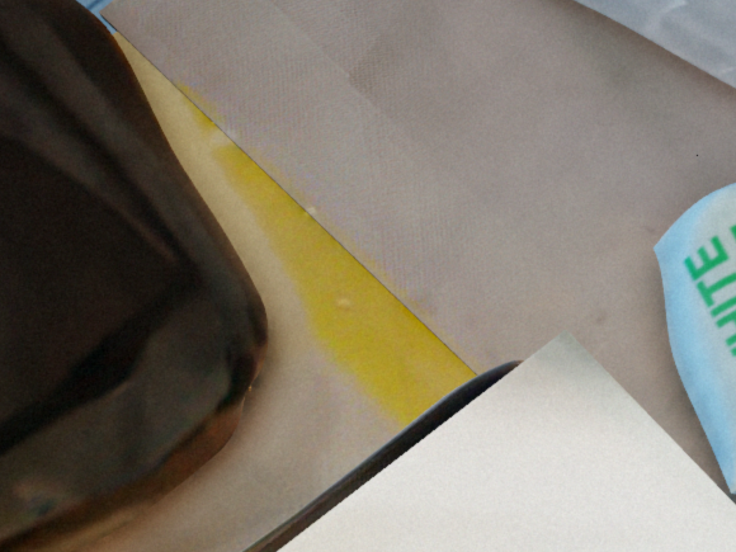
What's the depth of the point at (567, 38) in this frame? 1.69 metres
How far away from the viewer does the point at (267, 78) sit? 1.76 metres
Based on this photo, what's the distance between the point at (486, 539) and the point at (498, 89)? 0.43 metres
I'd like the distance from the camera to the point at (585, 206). 1.62 metres
